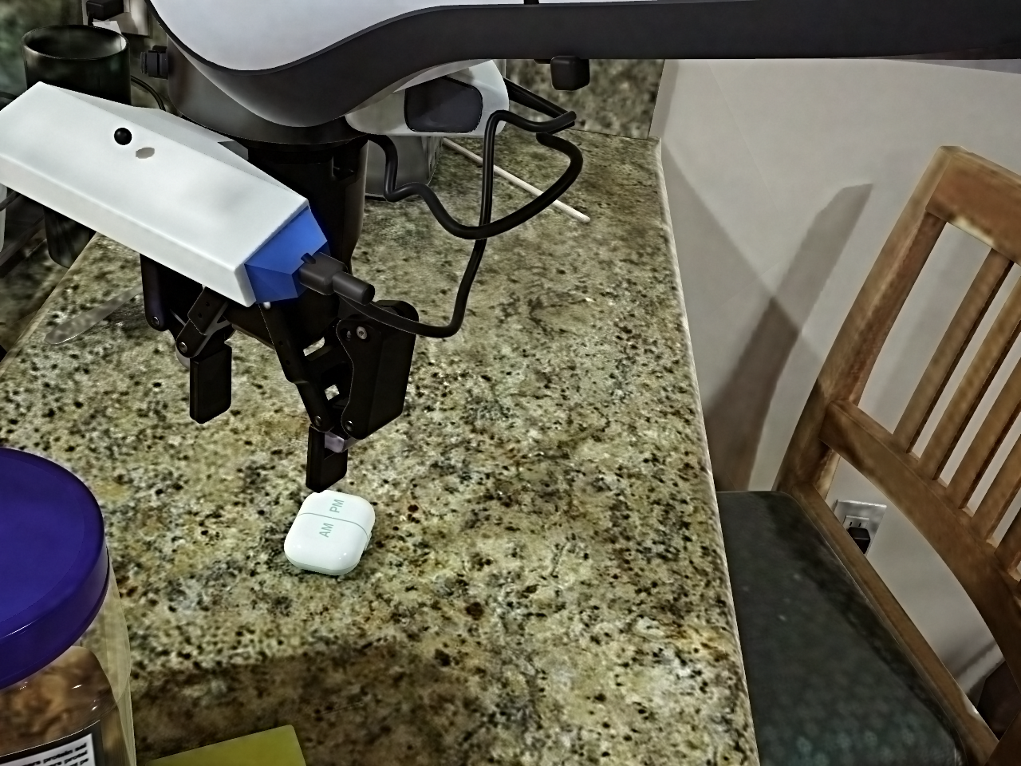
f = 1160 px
### Work out how far the white case seen at (315,538) is from the camera's viewpoint. In inches, please.
26.0

### width of the white case seen at (315,538) (inches)?
1.8

